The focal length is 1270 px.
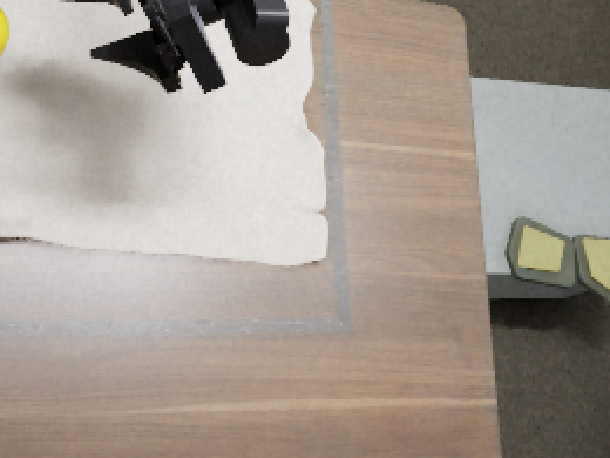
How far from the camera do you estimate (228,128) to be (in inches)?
63.31

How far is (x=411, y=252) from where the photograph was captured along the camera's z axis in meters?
1.675

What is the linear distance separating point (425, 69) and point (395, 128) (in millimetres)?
105

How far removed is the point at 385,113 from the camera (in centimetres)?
171.3

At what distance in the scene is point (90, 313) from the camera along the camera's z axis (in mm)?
1487

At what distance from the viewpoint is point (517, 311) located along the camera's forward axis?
2761 mm

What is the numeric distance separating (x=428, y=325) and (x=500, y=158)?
94.5 centimetres

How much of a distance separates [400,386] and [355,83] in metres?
0.409

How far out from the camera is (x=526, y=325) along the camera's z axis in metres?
2.762

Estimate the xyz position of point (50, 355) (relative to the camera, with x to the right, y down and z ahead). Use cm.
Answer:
(-28.3, 14.3, 145.7)

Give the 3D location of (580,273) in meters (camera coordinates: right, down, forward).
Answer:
(0.557, 0.089, 2.521)

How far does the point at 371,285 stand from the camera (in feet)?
5.379

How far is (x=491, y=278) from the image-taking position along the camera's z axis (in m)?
2.504

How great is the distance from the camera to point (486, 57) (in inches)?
114.07

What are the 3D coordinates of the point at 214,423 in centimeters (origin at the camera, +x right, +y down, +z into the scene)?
(-10.6, 23.1, 151.1)

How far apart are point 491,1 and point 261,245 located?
5.049 ft

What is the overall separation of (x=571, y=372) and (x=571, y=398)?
5.8cm
